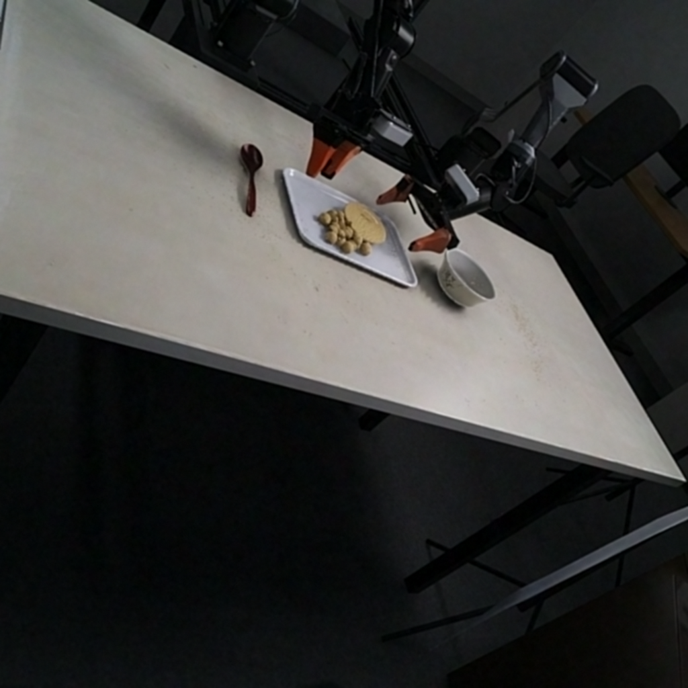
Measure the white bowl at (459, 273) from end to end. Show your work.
Actual span ≈ 10.8 cm
Endpoints: (442, 260), (485, 302)
Apparent span = √((485 − 442)² + (302 − 260)²) = 60 px
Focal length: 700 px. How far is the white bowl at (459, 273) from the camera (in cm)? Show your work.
Distance = focal length × actual span ÷ apparent span = 700 × 10.8 ÷ 60 = 126.0 cm
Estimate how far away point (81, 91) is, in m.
0.952
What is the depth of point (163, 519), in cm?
151.5
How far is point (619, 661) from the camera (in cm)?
144.5
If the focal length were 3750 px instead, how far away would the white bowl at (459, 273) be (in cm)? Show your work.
Distance = focal length × actual span ÷ apparent span = 3750 × 10.8 ÷ 60 = 675.0 cm
